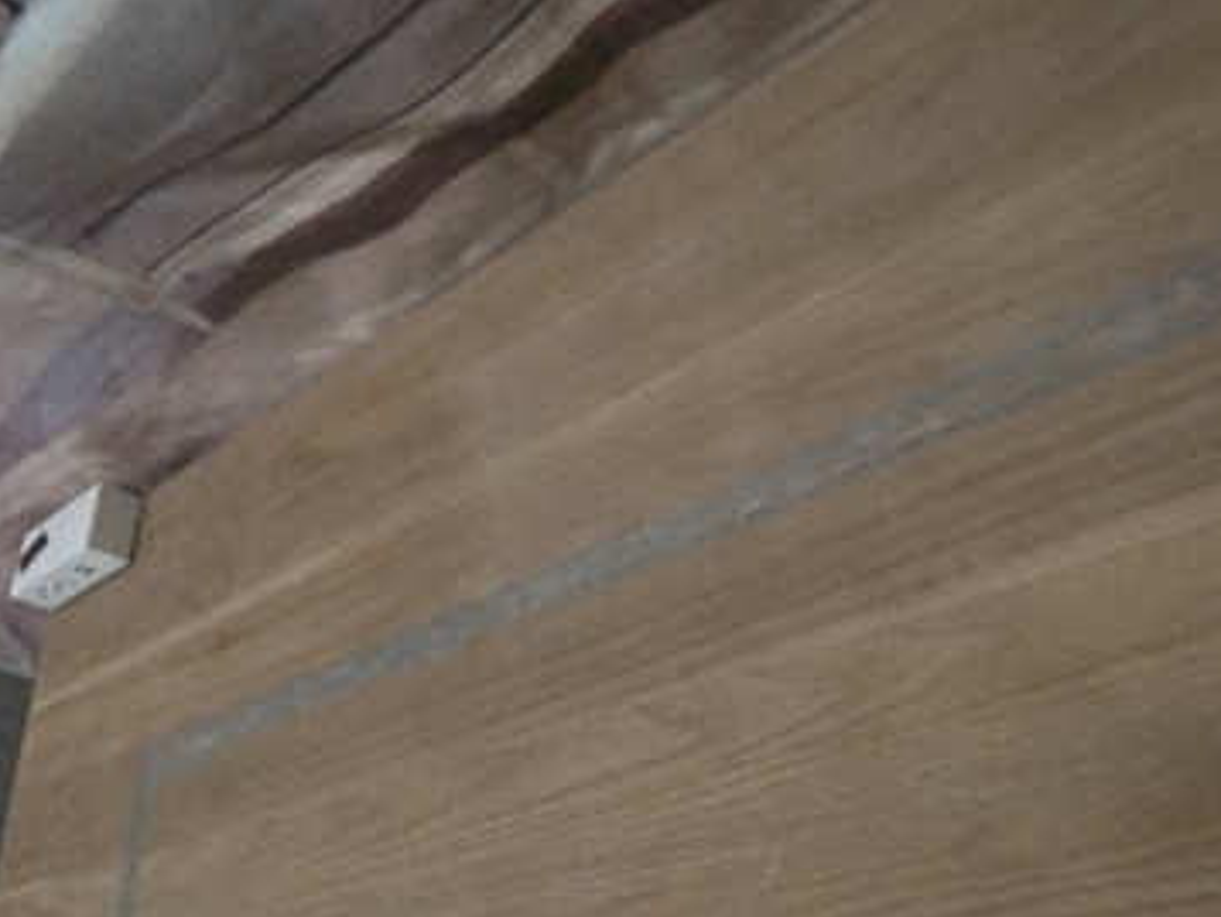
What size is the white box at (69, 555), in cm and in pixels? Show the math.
Physical size ≈ 15.7 cm
Endpoints: (10, 598), (140, 505)
Size in pixels = sqrt((140 - 10)^2 + (598 - 505)^2) = 160 px
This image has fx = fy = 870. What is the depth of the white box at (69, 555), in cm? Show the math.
Depth = focal length * physical size / size in pixels = 870 * 15.7 / 160 = 85.4 cm
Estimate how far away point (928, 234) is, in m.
0.422
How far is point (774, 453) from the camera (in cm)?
43.1
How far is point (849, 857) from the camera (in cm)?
34.5
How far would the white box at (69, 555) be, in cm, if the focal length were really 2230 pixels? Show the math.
Depth = focal length * physical size / size in pixels = 2230 * 15.7 / 160 = 218.8 cm
